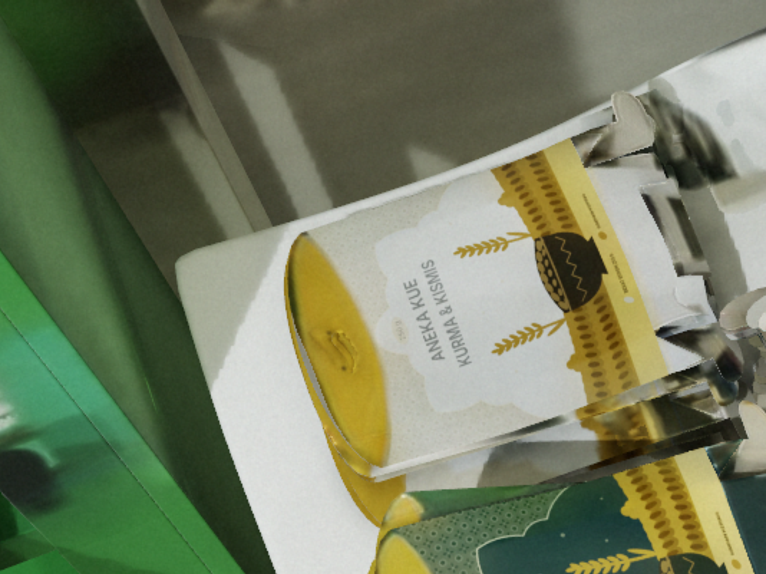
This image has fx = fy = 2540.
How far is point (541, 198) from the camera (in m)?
1.414
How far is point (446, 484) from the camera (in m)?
1.392
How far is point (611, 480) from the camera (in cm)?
128.0
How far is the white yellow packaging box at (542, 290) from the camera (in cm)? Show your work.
Actual size ≈ 22.8 cm
Edges: (312, 385), (694, 229)
Size in the image = √((694 − 312)² + (385 − 229)²) = 413 px
Distance from the camera = focal length × actual size / size in the image = 2540 × 22.8 / 413 = 140.2 cm
